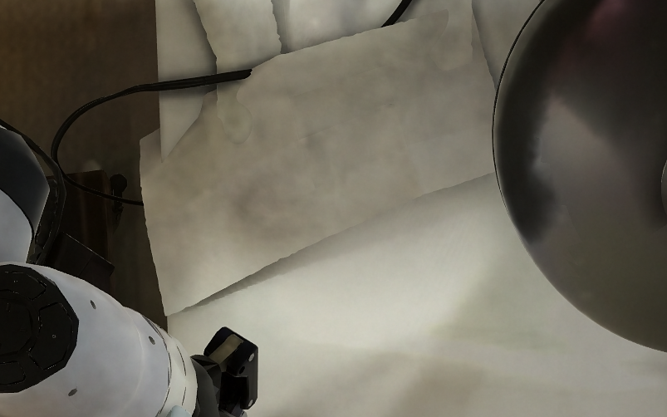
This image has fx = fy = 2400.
In camera coordinates, the white paper sheet at pixel (x=336, y=122) has a depth of 1.65 m.
In the depth comparison of the point at (x=360, y=167) and the point at (x=555, y=211), the closer one is the point at (x=555, y=211).
The z-distance from the camera to the black power cord at pixel (x=135, y=89) is 1.73 m.
In camera coordinates, the point at (x=21, y=12) has a depth of 2.63 m.
With the point at (x=123, y=365) set to zero depth, the point at (x=131, y=20) sits at 1.30 m.
Relative to the camera, the point at (x=546, y=78) sits at a depth of 1.02 m.
Seen from the camera, the point at (x=32, y=56) lies at a depth of 2.61 m.
